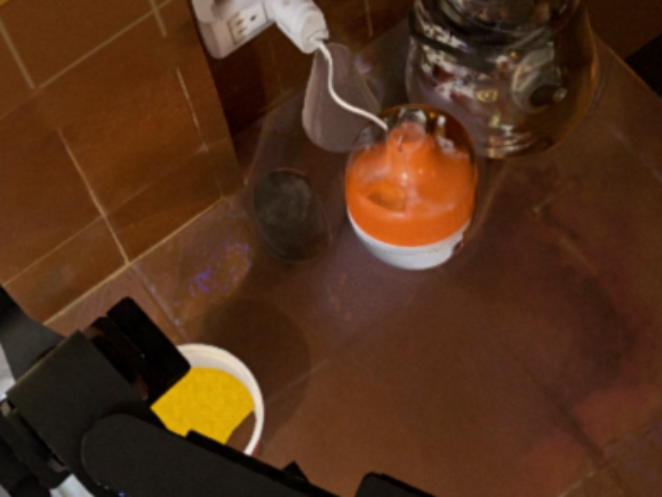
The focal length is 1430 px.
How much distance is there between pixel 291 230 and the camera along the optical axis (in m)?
1.185

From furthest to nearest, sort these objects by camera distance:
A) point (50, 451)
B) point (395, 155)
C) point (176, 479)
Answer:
point (395, 155), point (50, 451), point (176, 479)

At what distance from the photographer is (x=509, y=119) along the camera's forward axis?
1.212m

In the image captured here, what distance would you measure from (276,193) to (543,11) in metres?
0.260

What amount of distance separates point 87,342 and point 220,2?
362mm

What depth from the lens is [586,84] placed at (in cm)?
123.0

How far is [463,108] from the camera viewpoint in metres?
1.212

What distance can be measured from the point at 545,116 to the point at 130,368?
1.682ft

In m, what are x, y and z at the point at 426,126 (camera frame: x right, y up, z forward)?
(0.073, 0.094, 1.109)

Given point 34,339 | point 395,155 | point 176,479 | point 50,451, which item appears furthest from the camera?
point 395,155

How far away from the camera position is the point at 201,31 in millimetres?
1143

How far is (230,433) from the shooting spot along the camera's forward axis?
113.6 cm

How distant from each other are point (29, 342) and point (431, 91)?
1.488 ft

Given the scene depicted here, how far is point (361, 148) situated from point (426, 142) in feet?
0.197

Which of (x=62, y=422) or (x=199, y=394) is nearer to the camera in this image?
(x=62, y=422)

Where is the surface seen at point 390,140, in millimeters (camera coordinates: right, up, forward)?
(46, 84, 1116)

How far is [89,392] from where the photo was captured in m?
0.822

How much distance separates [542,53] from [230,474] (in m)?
0.509

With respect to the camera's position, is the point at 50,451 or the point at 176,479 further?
the point at 50,451

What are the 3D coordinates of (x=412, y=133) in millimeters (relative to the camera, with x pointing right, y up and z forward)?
(63, 88, 1105)

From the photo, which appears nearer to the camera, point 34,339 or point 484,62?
point 34,339

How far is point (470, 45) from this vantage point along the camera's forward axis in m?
1.149

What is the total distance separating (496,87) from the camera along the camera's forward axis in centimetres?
117.6
